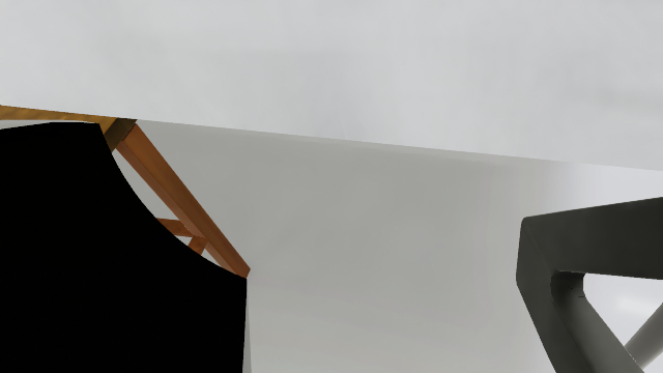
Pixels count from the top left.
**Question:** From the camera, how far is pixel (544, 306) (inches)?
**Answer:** 3.3

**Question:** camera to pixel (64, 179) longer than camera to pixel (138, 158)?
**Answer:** no

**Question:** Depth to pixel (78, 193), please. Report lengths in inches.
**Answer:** 0.7

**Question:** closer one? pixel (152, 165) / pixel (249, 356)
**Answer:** pixel (249, 356)

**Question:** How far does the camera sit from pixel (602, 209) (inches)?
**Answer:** 2.6

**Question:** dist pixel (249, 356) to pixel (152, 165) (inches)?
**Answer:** 26.5

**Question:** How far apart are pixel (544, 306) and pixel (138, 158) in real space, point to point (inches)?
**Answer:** 24.2

